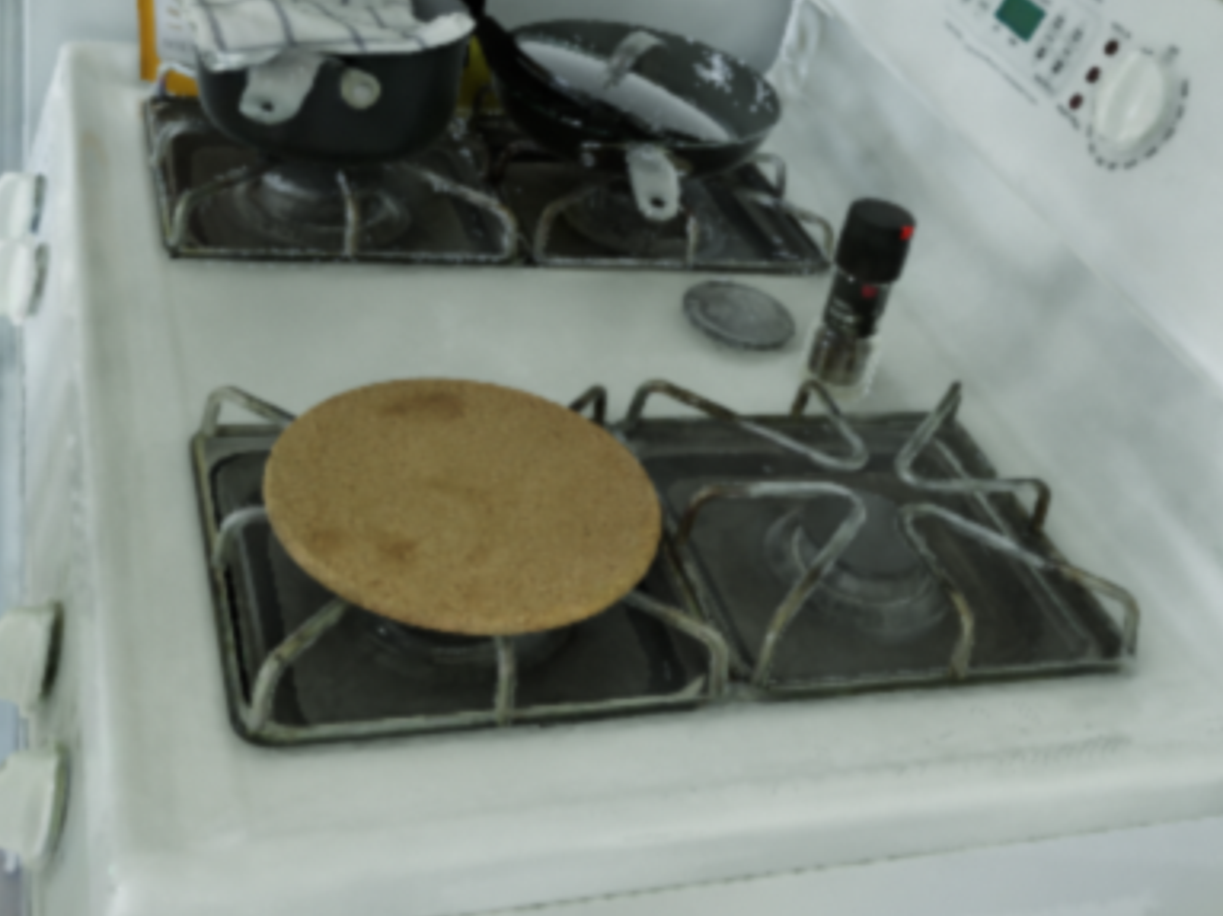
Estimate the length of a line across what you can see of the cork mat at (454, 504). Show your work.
Real size ≈ 17.8 cm
Edge pixels: (265, 481), (660, 531)
Size in pixels = sqrt((660 - 265)^2 + (531 - 481)^2) = 398 px
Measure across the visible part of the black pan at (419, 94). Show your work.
Real size ≈ 15.3 cm
Edge pixels: (204, 109), (456, 97)
Size in pixels = sqrt((456 - 204)^2 + (109 - 97)^2) = 252 px
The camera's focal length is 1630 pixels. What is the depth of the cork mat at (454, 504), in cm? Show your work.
Depth = focal length * real size / size in pixels = 1630 * 17.8 / 398 = 72.9 cm
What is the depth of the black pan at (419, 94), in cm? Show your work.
Depth = focal length * real size / size in pixels = 1630 * 15.3 / 252 = 99.0 cm
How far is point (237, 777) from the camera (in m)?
0.64
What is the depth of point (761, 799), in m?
0.66
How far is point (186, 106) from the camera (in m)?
1.12
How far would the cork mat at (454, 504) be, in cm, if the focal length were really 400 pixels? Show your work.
Depth = focal length * real size / size in pixels = 400 * 17.8 / 398 = 17.9 cm
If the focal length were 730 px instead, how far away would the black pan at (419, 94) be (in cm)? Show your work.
Depth = focal length * real size / size in pixels = 730 * 15.3 / 252 = 44.3 cm
